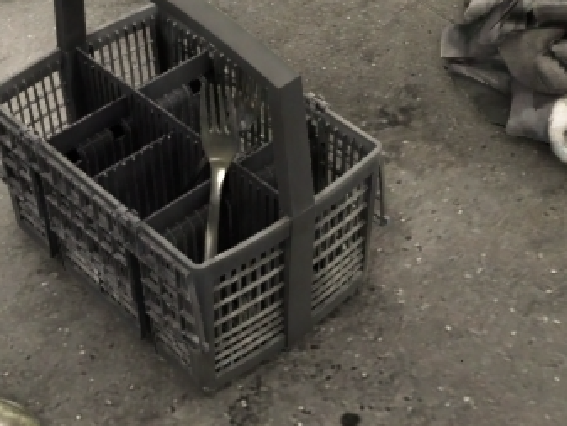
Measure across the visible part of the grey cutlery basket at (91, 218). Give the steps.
True size ≈ 25.5 cm
Opposite edges: (43, 55), (336, 306)
Size in the image = √((336 - 43)² + (306 - 55)²) = 386 px
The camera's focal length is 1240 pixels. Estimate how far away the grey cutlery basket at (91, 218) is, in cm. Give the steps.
Distance = focal length · true size / size in the image = 1240 · 25.5 / 386 = 81.9 cm
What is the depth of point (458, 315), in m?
0.80
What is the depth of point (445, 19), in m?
1.04
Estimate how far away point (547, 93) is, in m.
0.90
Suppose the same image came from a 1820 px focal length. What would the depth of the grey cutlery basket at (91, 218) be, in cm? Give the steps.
Distance = focal length · true size / size in the image = 1820 · 25.5 / 386 = 120.2 cm
